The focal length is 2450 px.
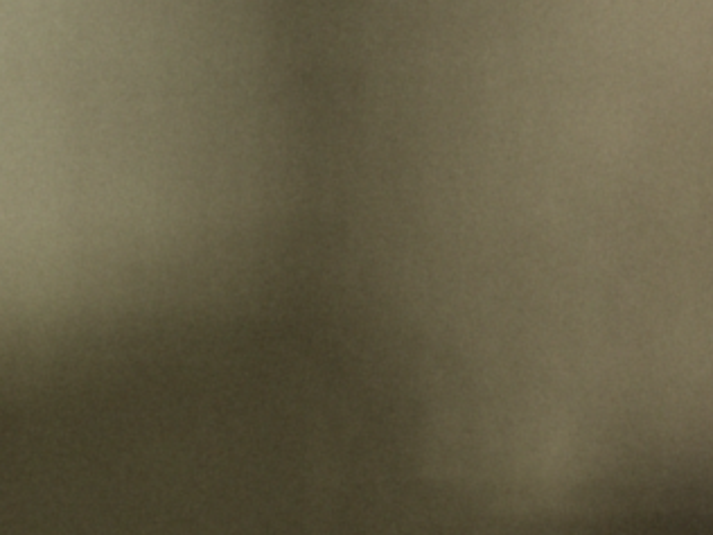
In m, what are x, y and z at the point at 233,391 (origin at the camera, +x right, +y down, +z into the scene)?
(-0.005, 0.005, 0.098)

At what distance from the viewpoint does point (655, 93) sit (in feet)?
0.317

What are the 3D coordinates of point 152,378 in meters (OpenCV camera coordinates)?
(-0.008, 0.004, 0.098)

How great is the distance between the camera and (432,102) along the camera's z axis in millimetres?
97

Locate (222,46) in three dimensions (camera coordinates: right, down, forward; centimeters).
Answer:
(-0.5, -0.9, 9.6)

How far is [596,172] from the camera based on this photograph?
9.7 centimetres

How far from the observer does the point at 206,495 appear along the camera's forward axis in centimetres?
9.9

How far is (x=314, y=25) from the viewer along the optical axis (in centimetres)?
9.6

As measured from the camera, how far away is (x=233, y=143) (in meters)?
0.097

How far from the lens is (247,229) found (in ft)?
0.320

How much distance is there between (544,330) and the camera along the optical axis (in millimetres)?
98

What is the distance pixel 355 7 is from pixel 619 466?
21 millimetres

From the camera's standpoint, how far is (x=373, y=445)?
9.9cm
